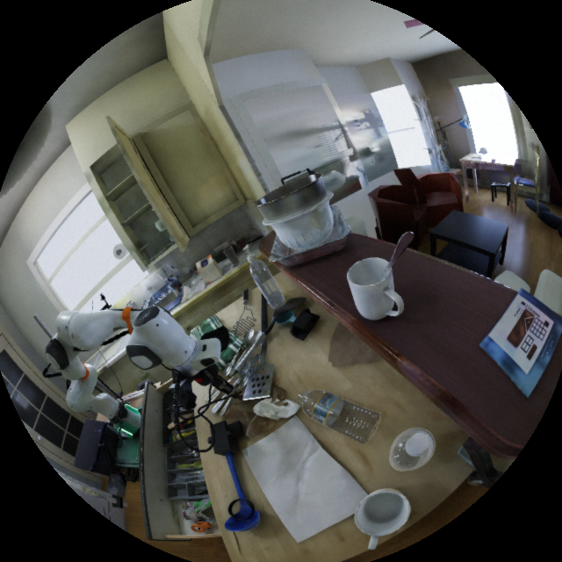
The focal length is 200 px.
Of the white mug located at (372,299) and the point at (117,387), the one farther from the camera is the point at (117,387).
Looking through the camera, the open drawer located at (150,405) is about 71.5 centimeters away.
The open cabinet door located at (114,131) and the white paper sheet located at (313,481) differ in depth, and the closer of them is the white paper sheet.
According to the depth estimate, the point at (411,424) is 27.8 centimeters from the camera.
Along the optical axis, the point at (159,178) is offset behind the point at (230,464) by 79.2 centimeters.
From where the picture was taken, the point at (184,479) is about 43.7 centimeters away.
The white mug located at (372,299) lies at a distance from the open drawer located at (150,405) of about 105.3 centimeters.
